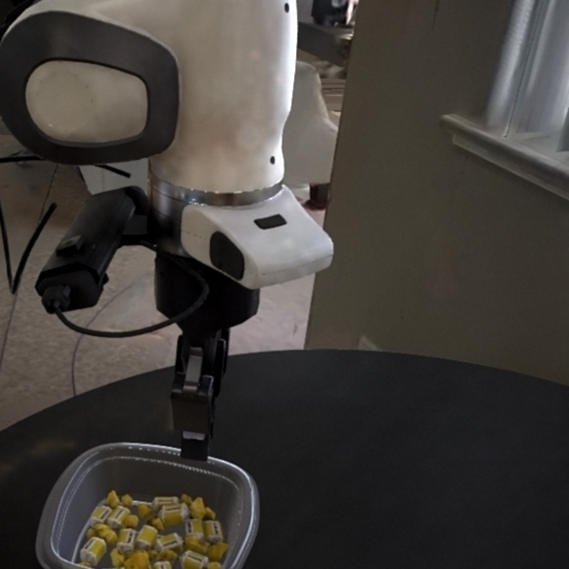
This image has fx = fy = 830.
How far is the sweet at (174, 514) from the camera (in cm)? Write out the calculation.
Real size ≈ 5.5 cm
Opposite edges: (144, 522), (203, 507)
Apparent size = √((203 − 144)² + (522 − 507)²) = 61 px
Depth = focal length × real size ÷ apparent size = 830 × 5.5 ÷ 61 = 74.8 cm
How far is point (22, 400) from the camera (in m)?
2.121
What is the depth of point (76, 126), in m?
0.473
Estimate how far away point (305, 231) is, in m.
0.509
